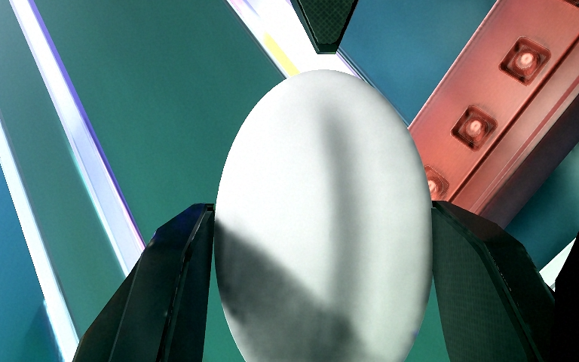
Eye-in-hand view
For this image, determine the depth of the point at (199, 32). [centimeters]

46.9 centimeters.

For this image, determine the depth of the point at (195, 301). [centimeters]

9.3 centimeters.

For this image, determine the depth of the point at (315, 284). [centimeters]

10.7 centimeters.

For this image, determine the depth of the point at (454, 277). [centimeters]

9.8 centimeters.

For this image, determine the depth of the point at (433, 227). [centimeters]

11.1 centimeters.

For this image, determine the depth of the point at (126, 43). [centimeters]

54.5 centimeters.

